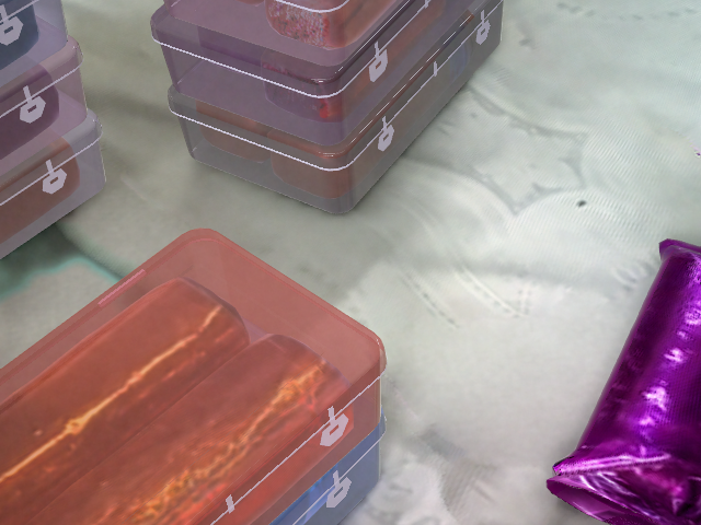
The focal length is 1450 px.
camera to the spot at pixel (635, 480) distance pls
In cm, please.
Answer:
Roughly 52.6 cm
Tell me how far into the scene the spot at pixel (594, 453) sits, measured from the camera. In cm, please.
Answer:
Roughly 53.2 cm
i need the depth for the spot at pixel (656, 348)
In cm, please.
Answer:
Roughly 56.1 cm
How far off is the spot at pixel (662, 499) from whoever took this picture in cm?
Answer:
Roughly 52.4 cm
